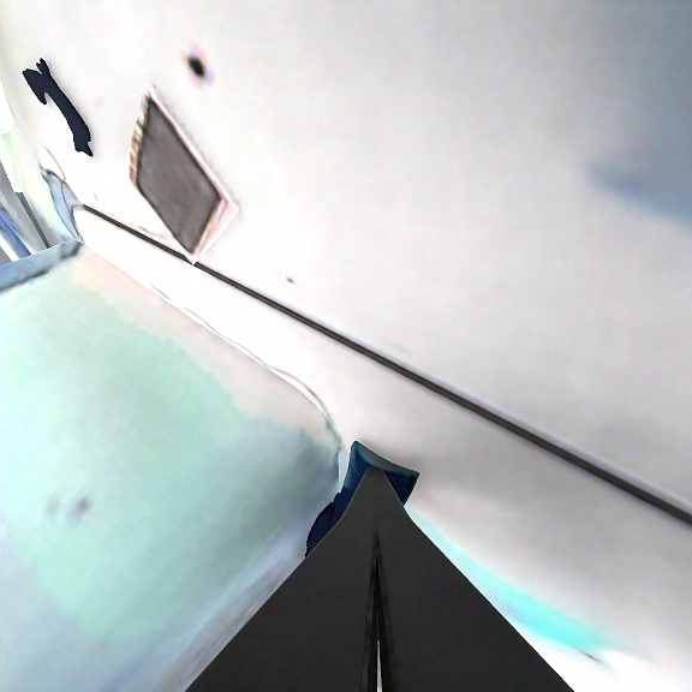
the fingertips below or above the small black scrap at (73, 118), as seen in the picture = below
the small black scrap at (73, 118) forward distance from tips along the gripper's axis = 1.9 centimetres
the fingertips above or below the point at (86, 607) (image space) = above
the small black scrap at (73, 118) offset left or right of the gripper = 8.6 centimetres left
